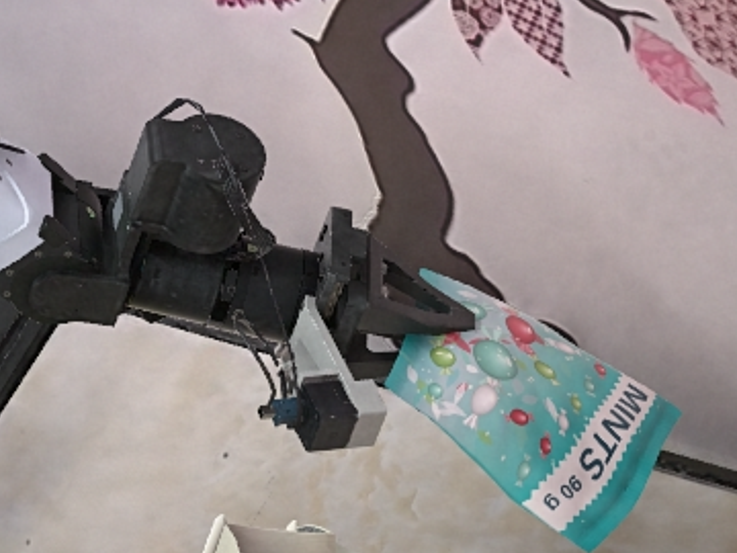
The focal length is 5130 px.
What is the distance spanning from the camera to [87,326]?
10.881ft

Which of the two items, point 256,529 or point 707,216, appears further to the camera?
point 707,216

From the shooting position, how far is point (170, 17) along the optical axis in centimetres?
324.2

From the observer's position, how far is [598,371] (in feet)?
10.136

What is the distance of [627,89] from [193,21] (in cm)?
29.3

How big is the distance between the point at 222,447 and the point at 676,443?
301 millimetres

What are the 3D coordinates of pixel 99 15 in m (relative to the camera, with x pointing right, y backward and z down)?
(-0.171, -3.265, -0.166)

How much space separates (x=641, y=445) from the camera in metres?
3.071

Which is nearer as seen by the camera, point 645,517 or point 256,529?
point 256,529

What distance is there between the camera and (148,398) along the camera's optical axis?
10.727 feet

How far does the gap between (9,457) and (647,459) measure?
16.74 inches

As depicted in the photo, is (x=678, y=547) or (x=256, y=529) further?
(x=678, y=547)

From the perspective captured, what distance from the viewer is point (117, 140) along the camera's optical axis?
3338mm

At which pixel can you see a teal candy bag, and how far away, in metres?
(602, 451), 3.054 metres

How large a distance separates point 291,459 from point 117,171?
252 millimetres

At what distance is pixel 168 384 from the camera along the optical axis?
3.279 meters

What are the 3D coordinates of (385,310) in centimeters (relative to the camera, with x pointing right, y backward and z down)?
(1.0, -303.3, 2.0)

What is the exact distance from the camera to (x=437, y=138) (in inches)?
126.80
